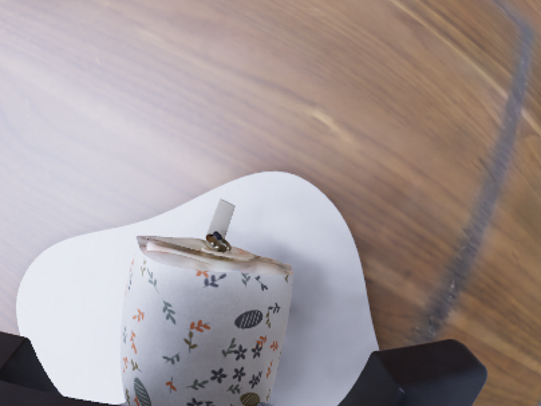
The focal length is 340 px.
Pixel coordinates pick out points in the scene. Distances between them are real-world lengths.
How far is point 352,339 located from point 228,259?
0.394 ft

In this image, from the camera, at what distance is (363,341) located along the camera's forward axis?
19.7 centimetres

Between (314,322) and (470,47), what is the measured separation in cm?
22.8

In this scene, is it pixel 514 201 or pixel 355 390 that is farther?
pixel 514 201

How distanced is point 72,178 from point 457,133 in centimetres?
24.8

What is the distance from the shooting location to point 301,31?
0.623 ft

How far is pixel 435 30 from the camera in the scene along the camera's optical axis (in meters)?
0.207

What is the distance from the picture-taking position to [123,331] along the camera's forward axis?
0.093m

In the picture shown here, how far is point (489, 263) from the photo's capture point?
21.7 centimetres

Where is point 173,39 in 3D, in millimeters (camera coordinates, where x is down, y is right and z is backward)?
(-96, -55, -177)

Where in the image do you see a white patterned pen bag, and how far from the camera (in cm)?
(233,304), 11.2 cm

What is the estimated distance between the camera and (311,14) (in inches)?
7.51

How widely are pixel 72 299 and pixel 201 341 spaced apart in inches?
4.44

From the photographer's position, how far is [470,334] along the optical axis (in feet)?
0.710

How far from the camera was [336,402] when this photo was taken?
0.196m

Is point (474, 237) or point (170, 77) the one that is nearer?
point (170, 77)

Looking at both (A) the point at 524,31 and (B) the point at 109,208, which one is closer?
(B) the point at 109,208

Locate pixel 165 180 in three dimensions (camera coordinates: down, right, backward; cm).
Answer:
(-1.2, -5.7, -17.9)
